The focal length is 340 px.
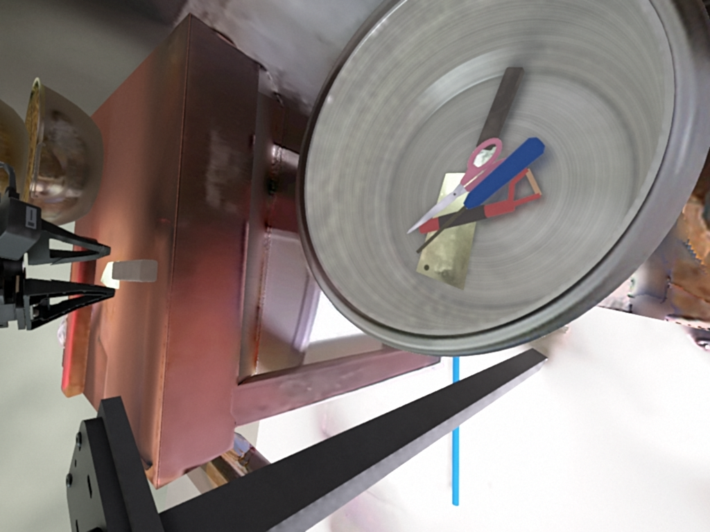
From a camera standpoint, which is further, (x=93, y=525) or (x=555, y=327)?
(x=555, y=327)

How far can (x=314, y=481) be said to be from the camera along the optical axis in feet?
0.88

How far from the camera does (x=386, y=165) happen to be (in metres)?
0.59

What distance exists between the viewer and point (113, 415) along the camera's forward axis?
23.1 centimetres

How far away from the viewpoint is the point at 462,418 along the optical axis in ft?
1.58

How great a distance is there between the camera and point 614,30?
1.044ft

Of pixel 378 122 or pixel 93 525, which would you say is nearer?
pixel 93 525

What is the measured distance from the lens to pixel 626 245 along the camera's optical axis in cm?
24.3

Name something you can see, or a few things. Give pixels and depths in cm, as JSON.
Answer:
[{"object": "blue pole", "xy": [455, 451], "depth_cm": 98.4}, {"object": "kitchen knife", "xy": [120, 269], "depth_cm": 47.3}, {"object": "pink scissors", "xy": [446, 200], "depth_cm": 51.2}, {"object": "cleaver", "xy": [445, 250], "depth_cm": 52.5}, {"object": "blue handled screwdriver", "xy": [473, 201], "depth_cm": 47.0}, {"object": "long red block", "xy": [73, 335], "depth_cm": 61.2}]

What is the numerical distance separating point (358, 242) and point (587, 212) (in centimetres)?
30.9

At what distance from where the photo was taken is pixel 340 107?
48.5 cm

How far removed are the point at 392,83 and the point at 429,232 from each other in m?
0.23

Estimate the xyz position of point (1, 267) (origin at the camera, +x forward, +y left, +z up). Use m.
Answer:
(0.325, 0.342, -0.002)

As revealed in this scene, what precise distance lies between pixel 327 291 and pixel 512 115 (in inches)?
14.19

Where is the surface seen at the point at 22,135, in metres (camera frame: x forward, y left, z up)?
(0.566, 0.560, 0.220)

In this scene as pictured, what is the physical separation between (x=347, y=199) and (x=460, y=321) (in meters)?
0.26

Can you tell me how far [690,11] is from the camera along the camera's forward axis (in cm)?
23.0

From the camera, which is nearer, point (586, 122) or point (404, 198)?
point (586, 122)
